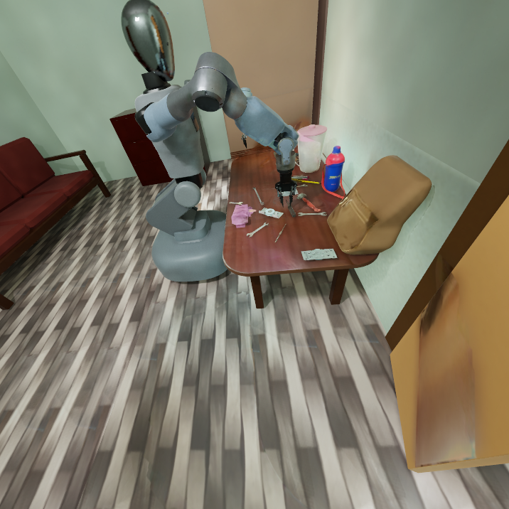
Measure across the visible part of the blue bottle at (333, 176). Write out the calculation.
Actual span: about 14.7 cm
Edges: (333, 165), (333, 195)
Span in the image = 195 - 165 = 30 px
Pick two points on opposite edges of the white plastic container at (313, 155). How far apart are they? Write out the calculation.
Actual span: about 20.7 cm
Edges: (304, 171), (311, 136)
Span in the image = sqrt((311 - 304)^2 + (171 - 136)^2) = 36 px
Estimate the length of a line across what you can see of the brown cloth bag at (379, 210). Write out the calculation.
Actual span: about 23.3 cm
Edges: (350, 190), (402, 226)
Span in the image = sqrt((402 - 350)^2 + (226 - 190)^2) = 63 px
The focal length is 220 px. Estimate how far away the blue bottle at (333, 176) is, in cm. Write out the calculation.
Distance from the camera = focal length * actual span / span in the image = 220 * 14.7 / 30 = 107.8 cm
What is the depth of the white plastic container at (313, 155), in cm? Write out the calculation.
Distance from the camera = focal length * actual span / span in the image = 220 * 20.7 / 36 = 126.5 cm
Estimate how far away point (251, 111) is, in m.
0.65
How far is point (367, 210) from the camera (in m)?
0.74
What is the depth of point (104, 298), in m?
1.54
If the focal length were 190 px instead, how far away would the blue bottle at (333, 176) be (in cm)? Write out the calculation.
Distance from the camera = focal length * actual span / span in the image = 190 * 14.7 / 30 = 93.1 cm
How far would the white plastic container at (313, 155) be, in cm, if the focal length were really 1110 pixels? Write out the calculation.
Distance from the camera = focal length * actual span / span in the image = 1110 * 20.7 / 36 = 638.2 cm
